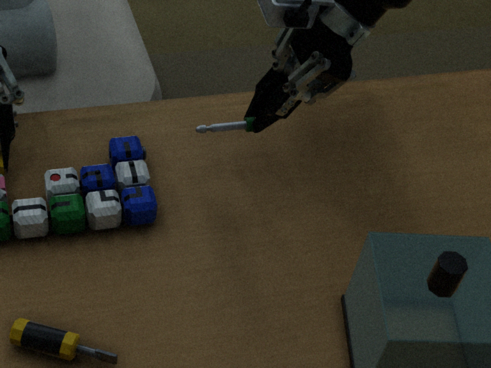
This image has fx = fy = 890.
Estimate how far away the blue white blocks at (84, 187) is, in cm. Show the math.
Real span ≈ 9.3 cm
Endpoints: (46, 194), (149, 177)
Span in the image = √((149 − 46)² + (194 − 177)²) = 104 px
Distance = focal length × real span ÷ span in the image = 890 × 9.3 ÷ 104 = 79.6 cm
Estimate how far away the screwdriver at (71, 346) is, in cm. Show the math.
Real span ≈ 8.7 cm
Endpoints: (11, 329), (117, 360)
Span in the image = √((117 − 11)² + (360 − 329)²) = 110 px
Distance = focal length × real span ÷ span in the image = 890 × 8.7 ÷ 110 = 70.4 cm
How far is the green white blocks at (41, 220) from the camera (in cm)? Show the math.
Real span ≈ 3.3 cm
Endpoints: (39, 197), (43, 235)
Span in the image = √((43 − 39)² + (235 − 197)²) = 38 px
Distance = focal length × real span ÷ span in the image = 890 × 3.3 ÷ 38 = 77.3 cm
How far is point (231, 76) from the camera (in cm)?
207.5
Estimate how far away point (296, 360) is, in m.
0.733
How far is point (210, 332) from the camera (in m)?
0.740
